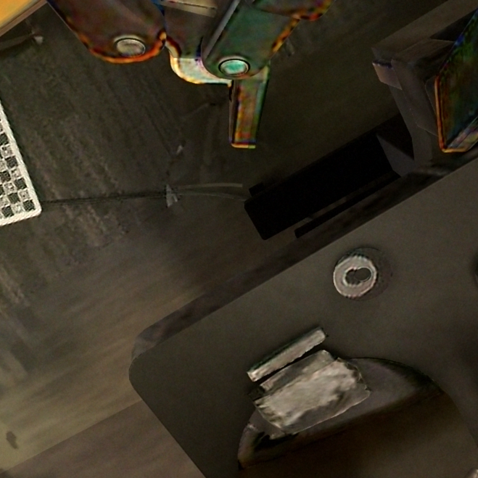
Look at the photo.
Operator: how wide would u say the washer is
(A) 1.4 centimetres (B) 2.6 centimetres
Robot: (B)
